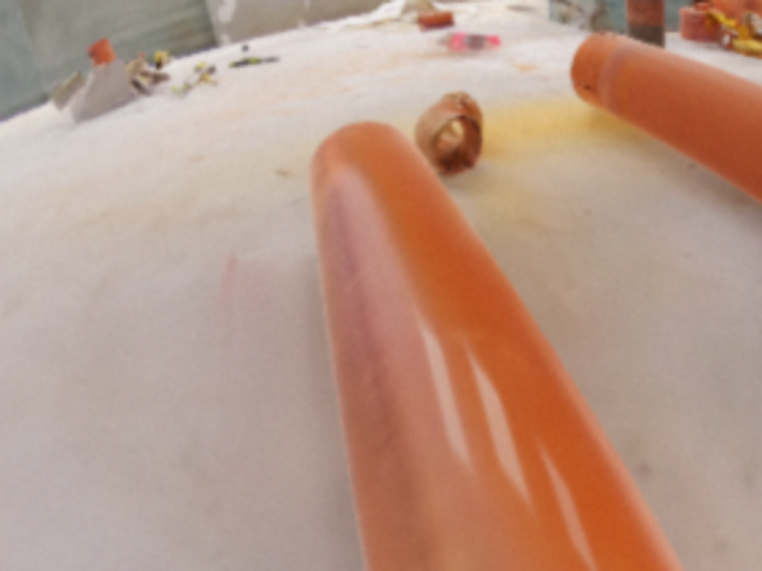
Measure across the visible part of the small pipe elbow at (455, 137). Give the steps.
Physical span ≈ 8.6 cm
Edges: (432, 105), (474, 164)
Apparent span = √((474 - 432)² + (164 - 105)²) = 72 px
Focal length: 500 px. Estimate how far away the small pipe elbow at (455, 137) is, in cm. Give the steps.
Depth = focal length · physical span / apparent span = 500 · 8.6 / 72 = 59.7 cm
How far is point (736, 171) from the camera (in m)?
0.388
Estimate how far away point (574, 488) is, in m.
0.131
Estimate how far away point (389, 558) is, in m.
0.139
